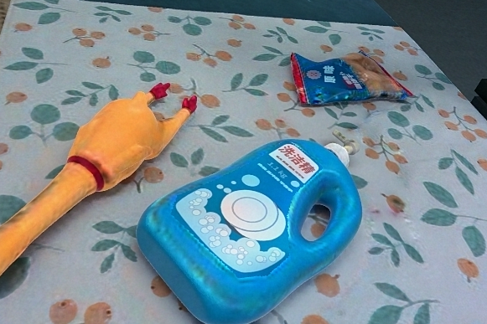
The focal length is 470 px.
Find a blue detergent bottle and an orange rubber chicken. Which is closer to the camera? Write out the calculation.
Blue detergent bottle: pixel (219, 223), depth: about 40.9 cm
Orange rubber chicken: pixel (110, 154), depth: about 45.6 cm
Comparison: 40.9 < 45.6
Answer: blue detergent bottle
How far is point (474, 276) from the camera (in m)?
0.499
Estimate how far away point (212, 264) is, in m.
0.377
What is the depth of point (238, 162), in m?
0.481
